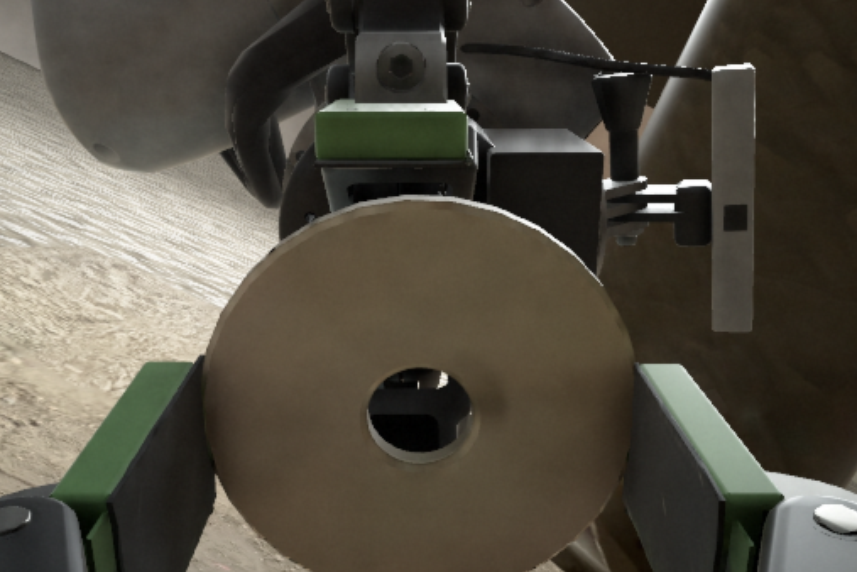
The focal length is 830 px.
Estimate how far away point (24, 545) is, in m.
0.071
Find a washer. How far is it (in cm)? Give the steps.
Location: (311, 469)
Opposite edges: (201, 384), (632, 408)
Apparent size = √((632 - 201)² + (408 - 384)²) = 432 px
Physical size ≈ 6.0 cm
Distance from the camera = focal length × physical size / apparent size = 830 × 6.0 / 432 = 11.5 cm
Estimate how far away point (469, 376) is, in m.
0.115
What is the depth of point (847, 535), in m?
0.072
